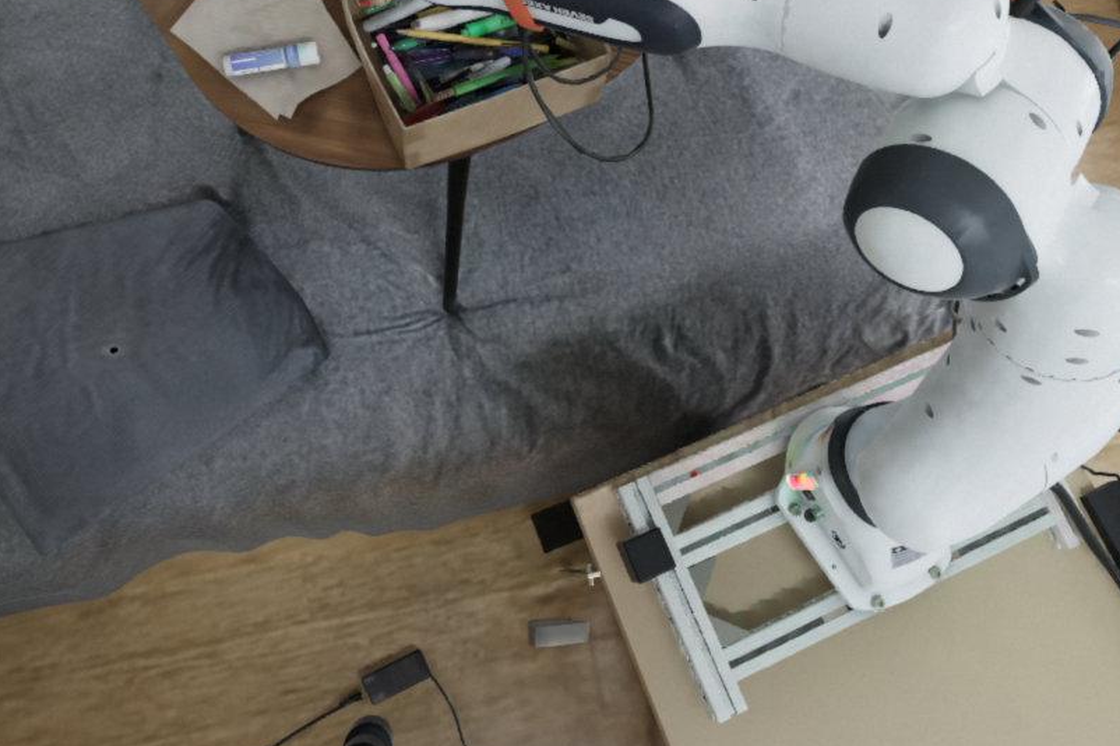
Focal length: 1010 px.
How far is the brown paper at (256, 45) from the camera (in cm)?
115.7
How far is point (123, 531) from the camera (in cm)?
150.2
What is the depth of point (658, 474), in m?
1.170
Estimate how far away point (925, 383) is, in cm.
81.6
